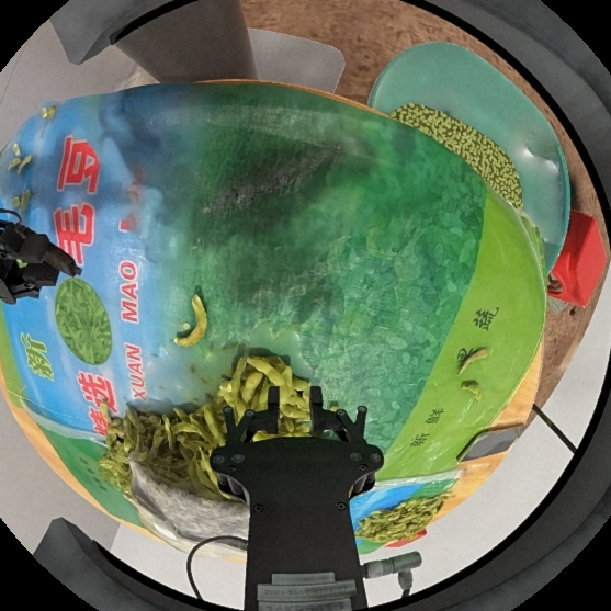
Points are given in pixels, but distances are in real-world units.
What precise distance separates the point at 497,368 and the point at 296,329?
28.2 cm

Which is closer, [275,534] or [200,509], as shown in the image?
[275,534]

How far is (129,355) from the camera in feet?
0.786

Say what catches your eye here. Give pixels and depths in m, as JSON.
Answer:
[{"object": "teal plastic basin", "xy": [442, 89], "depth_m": 0.303}, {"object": "pod", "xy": [199, 314], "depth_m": 0.218}]

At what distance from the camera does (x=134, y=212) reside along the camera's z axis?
18.4 centimetres

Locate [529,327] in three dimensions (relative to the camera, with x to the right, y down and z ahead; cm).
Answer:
(29.9, 3.3, 25.6)

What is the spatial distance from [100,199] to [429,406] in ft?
1.403

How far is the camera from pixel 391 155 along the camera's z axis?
18.7cm

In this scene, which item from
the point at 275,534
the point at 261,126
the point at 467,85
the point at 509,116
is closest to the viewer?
the point at 275,534

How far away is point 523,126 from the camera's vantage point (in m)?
0.293

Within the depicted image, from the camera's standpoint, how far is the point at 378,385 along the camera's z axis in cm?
26.4

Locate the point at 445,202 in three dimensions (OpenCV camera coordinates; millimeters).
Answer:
(130, -94, 202)

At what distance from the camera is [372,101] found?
22.6cm

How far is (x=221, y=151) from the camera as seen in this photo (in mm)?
177

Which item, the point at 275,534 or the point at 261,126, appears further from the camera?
the point at 261,126

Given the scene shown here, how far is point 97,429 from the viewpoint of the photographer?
282 millimetres

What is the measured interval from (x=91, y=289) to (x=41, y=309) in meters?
0.114

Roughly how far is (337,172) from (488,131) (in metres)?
0.468
